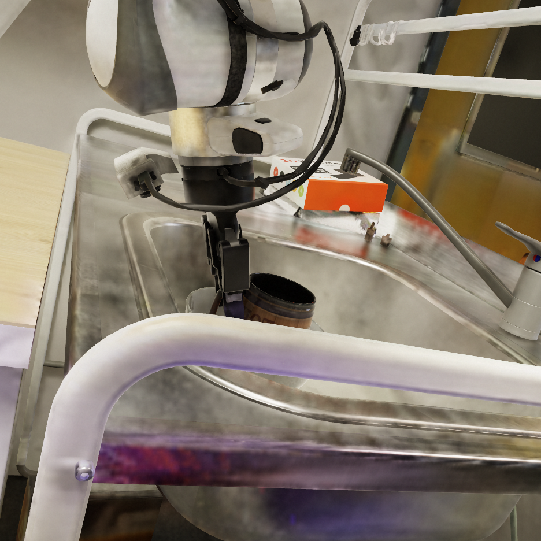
Prompt: Which is the far one, the point at (x=149, y=29) or the faucet at (x=504, y=295)? Use a full sentence.
Response: Of the point at (x=149, y=29) and the faucet at (x=504, y=295), the camera is farther from the faucet at (x=504, y=295).

Prompt: Find the depth of the point at (x=232, y=359). Give it in millimetres. Use a full sentence.
Response: In camera coordinates, the point at (x=232, y=359) has a depth of 238 mm.

Prompt: If I'm looking through this camera, how far away is the point at (x=222, y=167)? Give it in millimetres. Use a full sentence.
Response: In camera coordinates, the point at (x=222, y=167) has a depth of 555 mm.

Prompt: Say the depth of the point at (x=122, y=177). Give it in millimetres. Use a full sentence.
Response: As far as I can tell, the point at (x=122, y=177) is 497 mm from the camera.

